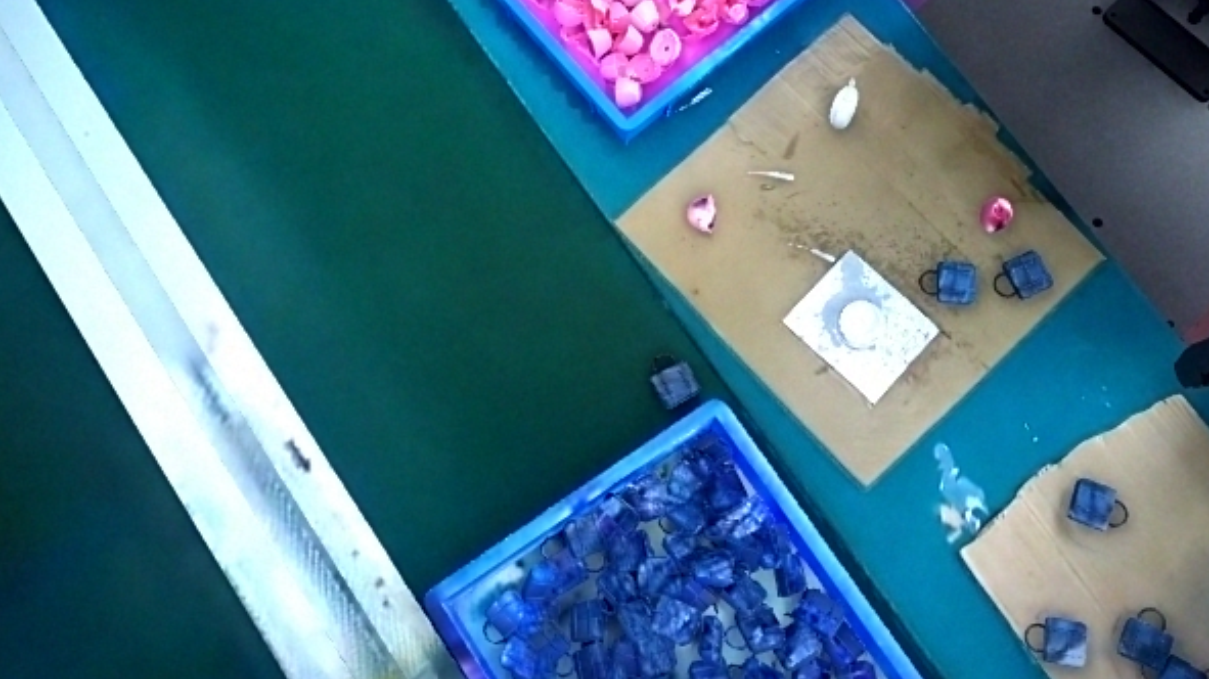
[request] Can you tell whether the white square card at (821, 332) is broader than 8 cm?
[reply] yes
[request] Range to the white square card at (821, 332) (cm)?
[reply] 144 cm
